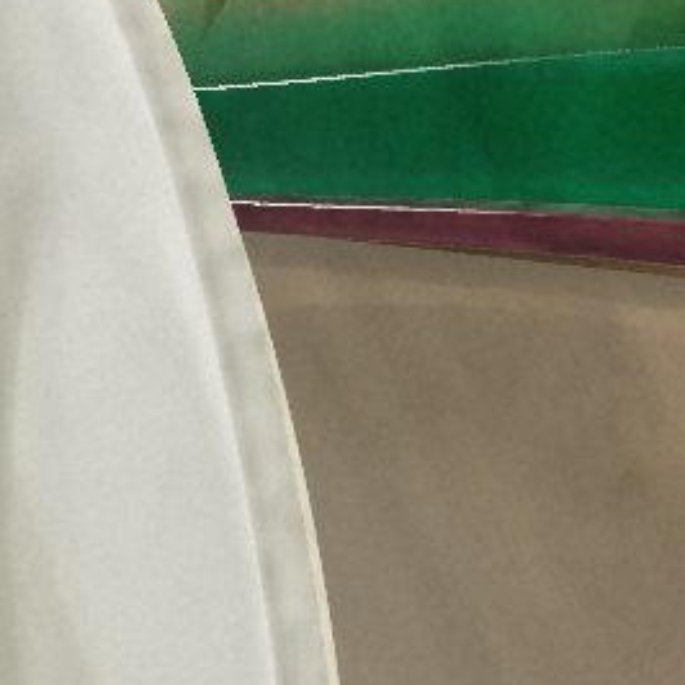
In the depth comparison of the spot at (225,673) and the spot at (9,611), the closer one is the spot at (225,673).
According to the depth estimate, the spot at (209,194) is 9 cm from the camera.
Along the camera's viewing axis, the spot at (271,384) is 9 cm out.
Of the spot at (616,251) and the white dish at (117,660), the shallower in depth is the spot at (616,251).
